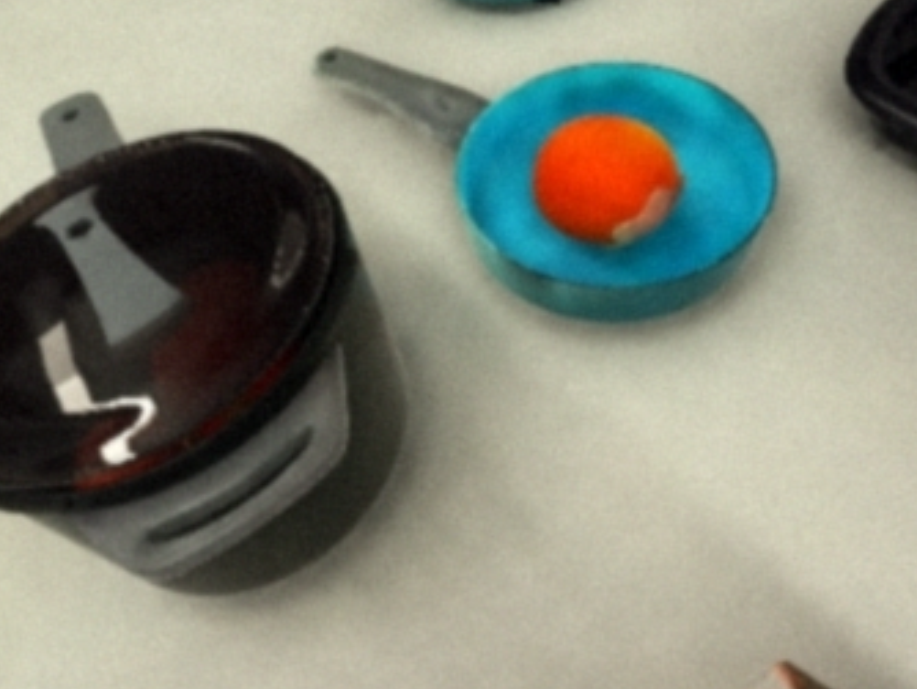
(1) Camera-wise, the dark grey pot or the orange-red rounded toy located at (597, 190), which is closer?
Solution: Pretty sure it's the dark grey pot.
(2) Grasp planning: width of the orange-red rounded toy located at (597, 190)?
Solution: About 5.0 cm, judging by the image.
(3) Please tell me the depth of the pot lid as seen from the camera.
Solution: Somewhere near 16.1 cm.
